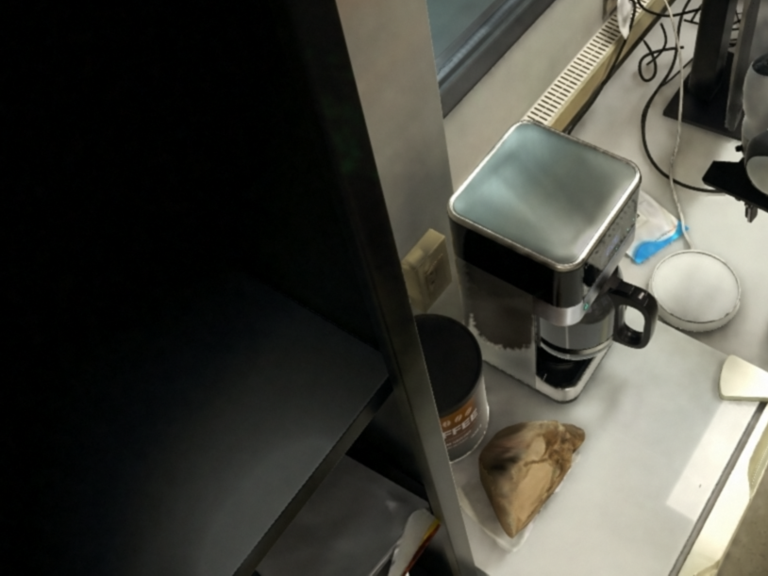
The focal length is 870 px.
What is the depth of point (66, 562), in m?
0.635
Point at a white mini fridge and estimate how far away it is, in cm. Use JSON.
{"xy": [738, 491], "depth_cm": 124.2}
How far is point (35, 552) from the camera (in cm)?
64.0
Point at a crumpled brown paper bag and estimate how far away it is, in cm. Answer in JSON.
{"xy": [517, 498], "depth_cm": 119.3}
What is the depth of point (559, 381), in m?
1.315
